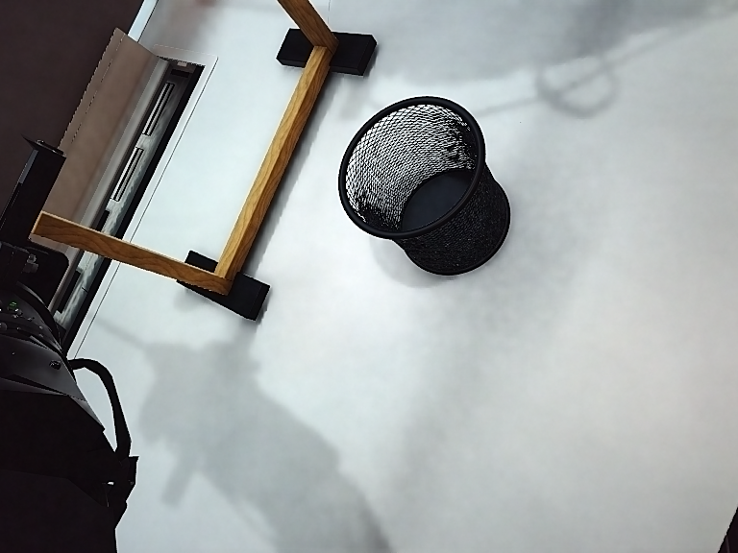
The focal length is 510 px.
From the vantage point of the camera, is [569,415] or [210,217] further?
[210,217]

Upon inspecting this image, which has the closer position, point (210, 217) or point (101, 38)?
point (210, 217)

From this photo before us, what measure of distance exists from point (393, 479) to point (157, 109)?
64.9cm

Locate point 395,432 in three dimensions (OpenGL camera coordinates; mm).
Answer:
(18, -112, -367)

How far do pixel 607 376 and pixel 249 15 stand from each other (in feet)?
1.631

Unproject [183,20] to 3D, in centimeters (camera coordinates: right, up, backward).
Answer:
(-22.4, 30.7, -59.6)

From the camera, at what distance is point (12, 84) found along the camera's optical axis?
1.702 feet

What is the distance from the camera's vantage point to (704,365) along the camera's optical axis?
30.2cm

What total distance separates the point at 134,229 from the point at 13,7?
0.252 metres

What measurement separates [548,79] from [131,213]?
441 millimetres

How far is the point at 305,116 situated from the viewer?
0.459 m

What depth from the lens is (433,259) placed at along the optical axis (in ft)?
1.152

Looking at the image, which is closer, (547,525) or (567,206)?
(547,525)

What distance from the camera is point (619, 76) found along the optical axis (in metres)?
0.363

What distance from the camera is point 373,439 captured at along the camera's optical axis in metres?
0.372

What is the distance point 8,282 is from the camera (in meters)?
0.184

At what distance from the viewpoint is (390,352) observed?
1.257 feet
